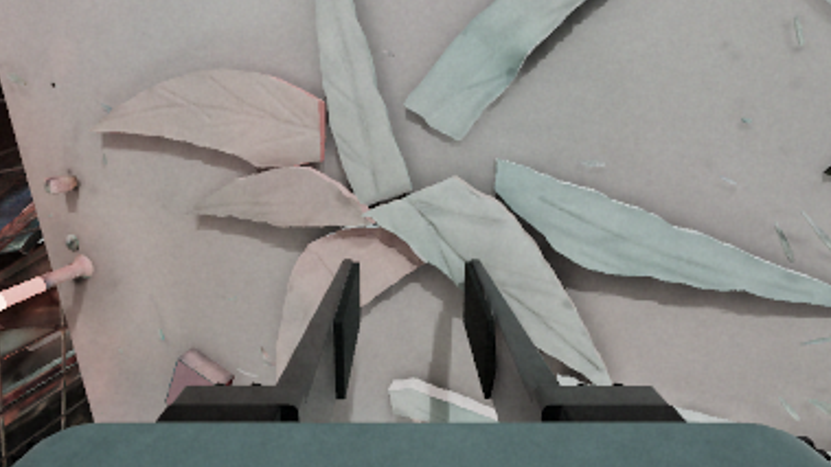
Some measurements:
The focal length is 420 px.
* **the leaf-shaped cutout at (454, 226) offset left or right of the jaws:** Right by 2cm
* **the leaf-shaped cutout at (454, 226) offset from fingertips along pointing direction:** 2cm
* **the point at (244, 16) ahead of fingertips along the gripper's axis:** 8cm
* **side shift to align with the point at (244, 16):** Left by 9cm
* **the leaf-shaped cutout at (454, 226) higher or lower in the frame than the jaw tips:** Higher
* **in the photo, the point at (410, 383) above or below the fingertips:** Below
